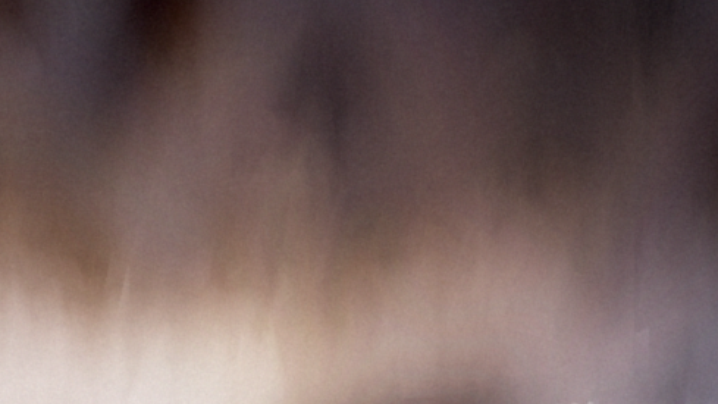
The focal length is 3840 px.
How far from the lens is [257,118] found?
9.923 feet

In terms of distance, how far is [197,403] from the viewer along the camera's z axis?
3064 millimetres

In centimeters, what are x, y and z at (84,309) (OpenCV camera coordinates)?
(-21.7, 8.5, 303.5)

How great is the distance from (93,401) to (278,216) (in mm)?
208

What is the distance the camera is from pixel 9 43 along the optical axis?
298.2 centimetres

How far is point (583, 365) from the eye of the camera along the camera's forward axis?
3.111m

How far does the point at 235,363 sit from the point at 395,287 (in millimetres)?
142

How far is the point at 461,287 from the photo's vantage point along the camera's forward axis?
3.079m

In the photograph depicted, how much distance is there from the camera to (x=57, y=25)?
2.985 meters

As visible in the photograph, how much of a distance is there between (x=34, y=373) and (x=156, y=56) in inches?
10.66

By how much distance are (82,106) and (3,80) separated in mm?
66

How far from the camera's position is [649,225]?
121.80 inches

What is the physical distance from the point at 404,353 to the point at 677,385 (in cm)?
22.8

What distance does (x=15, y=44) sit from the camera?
9.786 feet

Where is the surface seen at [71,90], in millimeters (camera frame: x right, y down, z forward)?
(-225, -87, 2997)

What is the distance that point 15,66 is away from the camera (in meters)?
2.986

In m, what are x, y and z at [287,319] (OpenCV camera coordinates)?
(-0.057, 0.094, 3.063)

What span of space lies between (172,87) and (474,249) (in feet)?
0.915
